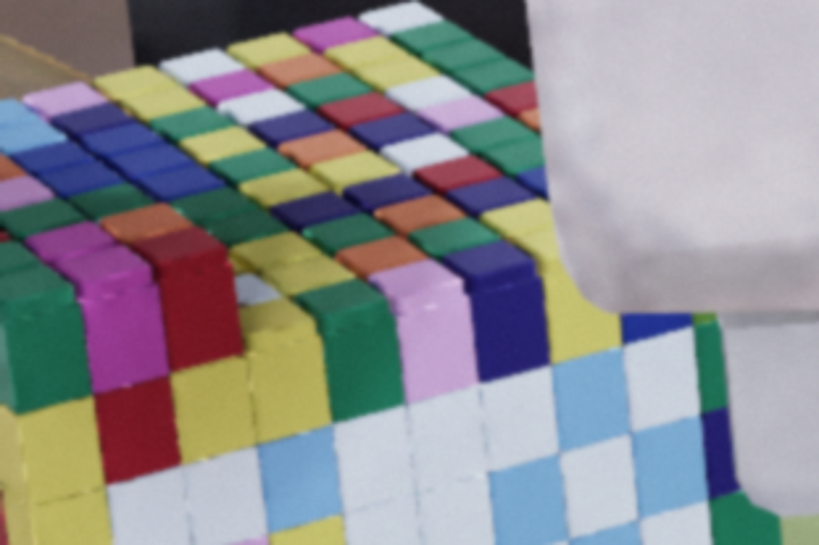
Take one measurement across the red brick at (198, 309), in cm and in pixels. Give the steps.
Actual span ~ 1.3 cm
Edges: (174, 232), (214, 360)
Apparent span = sqrt((214 - 174)**2 + (360 - 232)**2) = 134 px
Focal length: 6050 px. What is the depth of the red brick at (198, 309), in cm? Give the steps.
Distance = focal length * actual span / apparent span = 6050 * 1.3 / 134 = 58.7 cm
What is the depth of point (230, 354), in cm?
58.6
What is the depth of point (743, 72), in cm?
41.1
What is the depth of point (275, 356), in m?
0.59
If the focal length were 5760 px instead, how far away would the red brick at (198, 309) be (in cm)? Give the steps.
Distance = focal length * actual span / apparent span = 5760 * 1.3 / 134 = 55.9 cm
